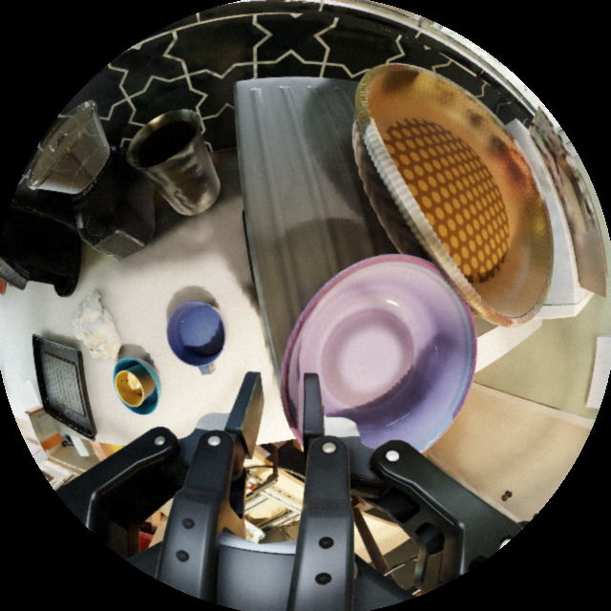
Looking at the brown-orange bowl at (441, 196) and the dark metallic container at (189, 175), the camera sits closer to the brown-orange bowl.
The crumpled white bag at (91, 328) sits 0.282 meters from the camera.
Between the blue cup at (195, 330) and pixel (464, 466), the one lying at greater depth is pixel (464, 466).
